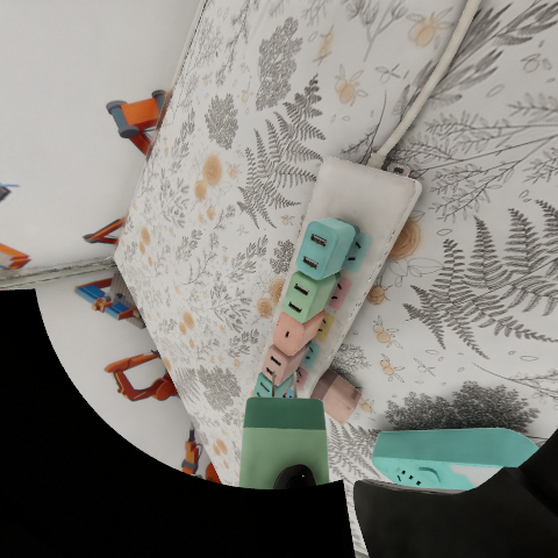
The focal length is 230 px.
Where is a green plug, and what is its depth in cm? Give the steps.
Location: (278, 446)
Opposite edges: (242, 430), (326, 430)
Size in the image = 326 - 242 = 84 px
Actual size ~ 4.0 cm
Distance from the camera = focal length * actual size / size in the image = 230 * 4.0 / 84 = 11.0 cm
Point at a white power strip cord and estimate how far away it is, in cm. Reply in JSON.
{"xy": [408, 119], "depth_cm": 17.1}
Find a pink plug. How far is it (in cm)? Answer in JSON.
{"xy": [337, 392], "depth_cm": 25.1}
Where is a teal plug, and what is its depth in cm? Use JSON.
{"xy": [334, 250], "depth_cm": 16.2}
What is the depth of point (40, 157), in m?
0.350
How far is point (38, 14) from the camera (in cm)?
23.2
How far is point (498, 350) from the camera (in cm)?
17.9
